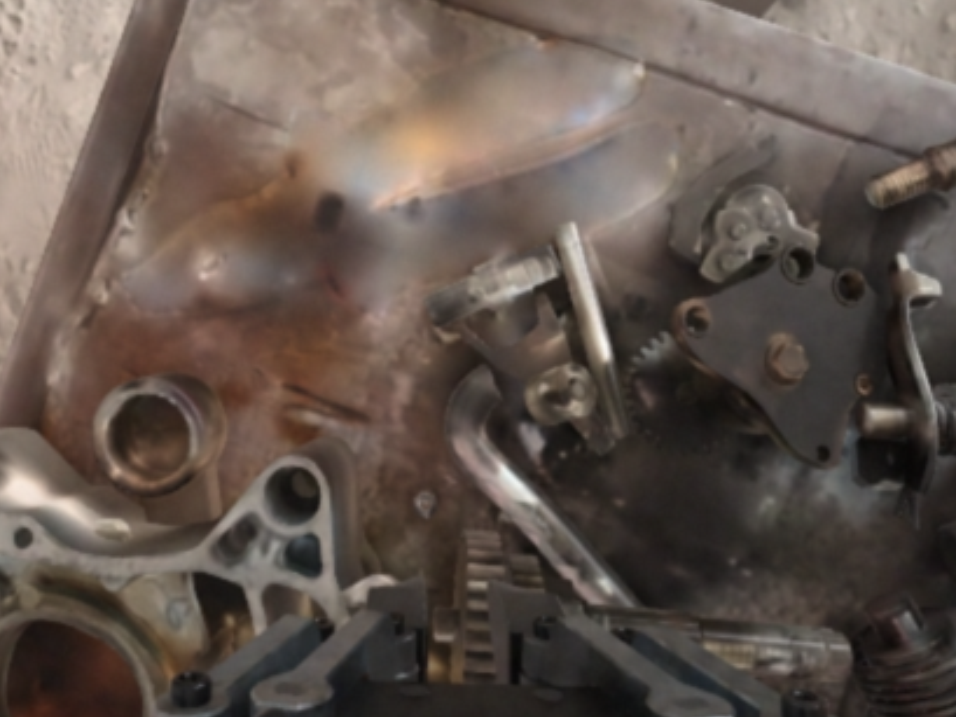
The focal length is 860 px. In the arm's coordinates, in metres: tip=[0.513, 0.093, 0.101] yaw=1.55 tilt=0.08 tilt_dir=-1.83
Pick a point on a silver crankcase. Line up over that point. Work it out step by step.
Silver crankcase: pixel (73, 554)
Going straight down, the gripper lands at: (462, 533)
Gap right in the picture ≈ -0.117 m
Gap up in the picture ≈ -0.002 m
Picture right, in the arm's axes = (cos(yaw), sin(yaw)) = (cos(1.55), sin(1.55)) = (0.021, 1.000)
Picture up, in the arm's axes = (-sin(yaw), cos(yaw)) = (-1.000, 0.021)
Move = gap right × picture right + gap up × picture up = -0.117 × (0.021, 1.000) + (-0.002) × (-1.000, 0.021) = (0.000, -0.117) m
Goal = tip + move = (0.513, 0.093) + (0.000, -0.117) = (0.513, -0.024) m
Distance to move = √(0.000² + (-0.117)²) = 0.117 m
Lined up already (within 0.02 m)? 0.117 ≥ 0.02, so no
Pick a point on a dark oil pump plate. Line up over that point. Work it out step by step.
Dark oil pump plate: pixel (770, 339)
Going straight down, the gripper lands at: (462, 533)
Gap right in the picture ≈ 0.097 m
Gap up in the picture ≈ 0.065 m
Picture right, in the arm's axes = (cos(yaw), sin(yaw)) = (cos(1.55), sin(1.55)) = (0.021, 1.000)
Picture up, in the arm's axes = (-sin(yaw), cos(yaw)) = (-1.000, 0.021)
Move = gap right × picture right + gap up × picture up = 0.097 × (0.021, 1.000) + 0.065 × (-1.000, 0.021) = (-0.063, 0.098) m
Goal = tip + move = (0.513, 0.093) + (-0.063, 0.098) = (0.450, 0.191) m
Distance to move = √((-0.063)² + 0.098²) = 0.117 m
Lined up already (within 0.02 m)? 0.117 ≥ 0.02, so no
